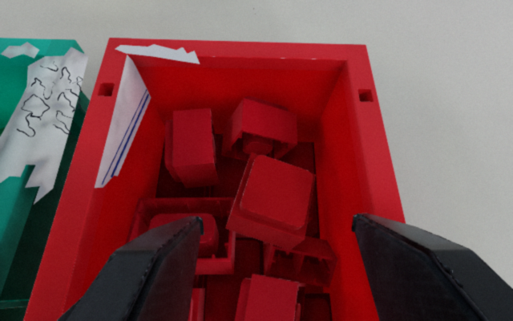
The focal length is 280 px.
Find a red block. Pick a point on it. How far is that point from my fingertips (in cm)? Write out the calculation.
Where the fingertips would meet: at (273, 232), depth ≈ 7.4 cm
Red block: at (268, 205), depth ≈ 10.9 cm
Forward = object depth − fingertip depth = 10.9 − 7.4 = 3.5 cm
Right of the fingertips ≈ 0.0 cm
Down from the fingertips ≈ -0.2 cm
Straight-line distance = √(forward² + right² + down²) = √(3.5² + 0.0² + (-0.2)²) = 3.5 cm
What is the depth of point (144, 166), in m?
0.143
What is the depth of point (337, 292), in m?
0.134
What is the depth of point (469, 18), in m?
0.262
